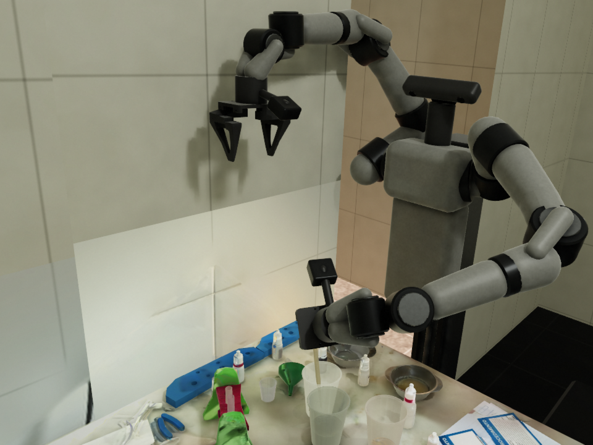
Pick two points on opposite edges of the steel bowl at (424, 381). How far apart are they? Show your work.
Actual span ≈ 11.0 cm
Opposite edges: (384, 375), (440, 389)
Span in the image = sqrt((440 - 384)^2 + (389 - 375)^2) = 58 px
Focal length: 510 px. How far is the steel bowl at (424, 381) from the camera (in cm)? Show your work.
Distance from the camera = focal length * actual span / span in the image = 510 * 11.0 / 58 = 96.7 cm
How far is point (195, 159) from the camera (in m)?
0.971
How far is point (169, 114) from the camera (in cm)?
90.6
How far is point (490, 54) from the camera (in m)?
2.349
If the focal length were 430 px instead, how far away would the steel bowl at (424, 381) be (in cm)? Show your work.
Distance from the camera = focal length * actual span / span in the image = 430 * 11.0 / 58 = 81.6 cm
